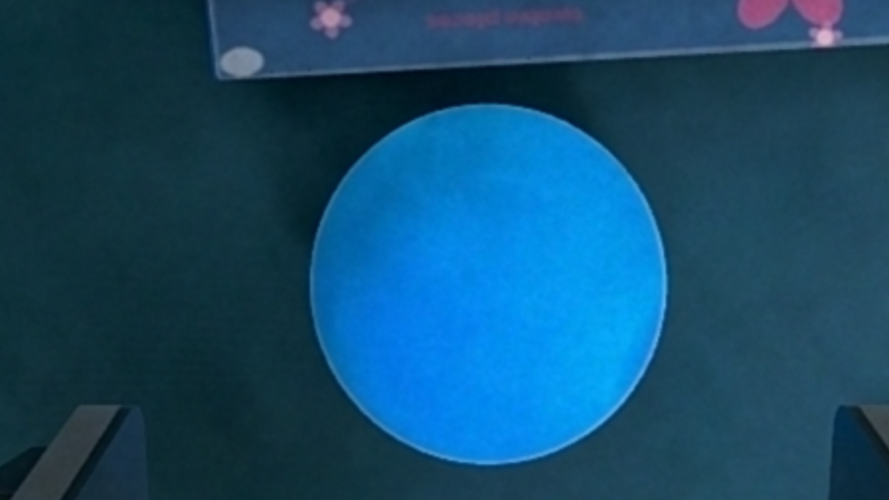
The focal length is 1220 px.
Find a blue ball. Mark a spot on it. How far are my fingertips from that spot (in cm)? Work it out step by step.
Where the fingertips would meet: at (488, 452), depth ≈ 15.7 cm
Blue ball: at (550, 253), depth ≈ 18.9 cm
Forward = object depth − fingertip depth = 18.9 − 15.7 = 3.2 cm
Right of the fingertips ≈ 1.0 cm
Down from the fingertips ≈ -2.2 cm
Total distance = √(forward² + right² + down²) = √(3.2² + 1.0² + (-2.2)²) = 4.0 cm
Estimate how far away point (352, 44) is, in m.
0.21
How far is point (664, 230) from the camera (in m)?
0.25
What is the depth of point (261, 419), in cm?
25.4
